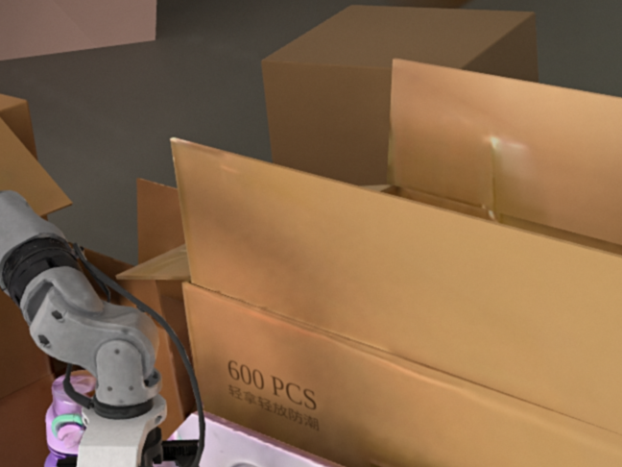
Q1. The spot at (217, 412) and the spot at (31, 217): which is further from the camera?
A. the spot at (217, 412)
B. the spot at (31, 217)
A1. A

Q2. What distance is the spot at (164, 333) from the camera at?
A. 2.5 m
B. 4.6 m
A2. A

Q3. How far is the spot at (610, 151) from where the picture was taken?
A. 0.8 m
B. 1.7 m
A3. B

